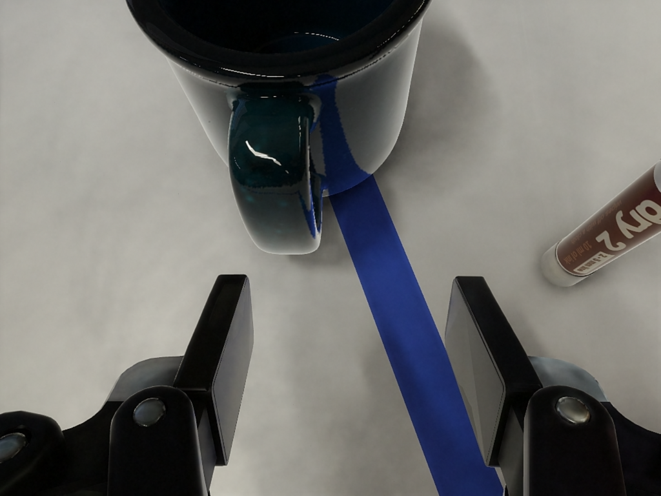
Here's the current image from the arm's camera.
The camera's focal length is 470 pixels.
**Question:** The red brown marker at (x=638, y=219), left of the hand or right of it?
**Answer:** Right.

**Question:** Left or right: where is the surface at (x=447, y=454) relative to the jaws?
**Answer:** Right.

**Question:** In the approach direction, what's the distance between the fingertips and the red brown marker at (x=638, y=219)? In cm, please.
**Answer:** Roughly 2.8 centimetres.

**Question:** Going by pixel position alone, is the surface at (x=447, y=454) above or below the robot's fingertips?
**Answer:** Below.

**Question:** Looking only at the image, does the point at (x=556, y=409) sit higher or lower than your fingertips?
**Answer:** Lower.

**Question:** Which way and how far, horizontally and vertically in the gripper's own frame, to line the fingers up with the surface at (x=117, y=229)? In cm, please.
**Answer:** Left 10.5 centimetres; down 3.0 centimetres.

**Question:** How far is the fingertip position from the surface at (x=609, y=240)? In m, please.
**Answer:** Roughly 0.096 metres.

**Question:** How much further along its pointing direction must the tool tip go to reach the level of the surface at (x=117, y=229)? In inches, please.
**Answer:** Roughly 3.9 inches.

